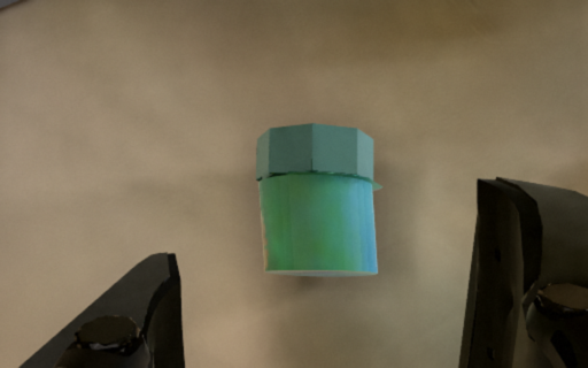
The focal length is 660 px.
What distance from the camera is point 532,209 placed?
0.095 m

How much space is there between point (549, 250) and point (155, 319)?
0.060 metres

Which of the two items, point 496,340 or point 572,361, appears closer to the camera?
point 572,361

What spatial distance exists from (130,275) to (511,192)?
65 mm

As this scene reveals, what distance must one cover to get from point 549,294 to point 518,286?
0.052 feet

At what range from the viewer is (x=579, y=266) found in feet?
0.287

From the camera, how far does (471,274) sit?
12.0cm

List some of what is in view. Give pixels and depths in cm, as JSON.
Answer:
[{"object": "small jar", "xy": [322, 214], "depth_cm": 14.5}]

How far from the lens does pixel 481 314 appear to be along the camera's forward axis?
0.370ft

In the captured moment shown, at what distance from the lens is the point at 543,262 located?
8.8 centimetres

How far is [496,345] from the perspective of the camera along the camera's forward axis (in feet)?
0.357

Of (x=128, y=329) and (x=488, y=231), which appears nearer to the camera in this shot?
(x=128, y=329)

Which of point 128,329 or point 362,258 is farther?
point 362,258

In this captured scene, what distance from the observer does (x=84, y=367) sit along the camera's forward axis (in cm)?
7.4

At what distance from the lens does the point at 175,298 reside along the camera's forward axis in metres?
0.114

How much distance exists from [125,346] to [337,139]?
80 millimetres

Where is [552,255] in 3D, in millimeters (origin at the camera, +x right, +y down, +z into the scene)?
(35, 10, 88)

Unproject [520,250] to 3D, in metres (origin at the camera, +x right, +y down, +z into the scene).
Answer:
(0.032, 0.009, 0.092)
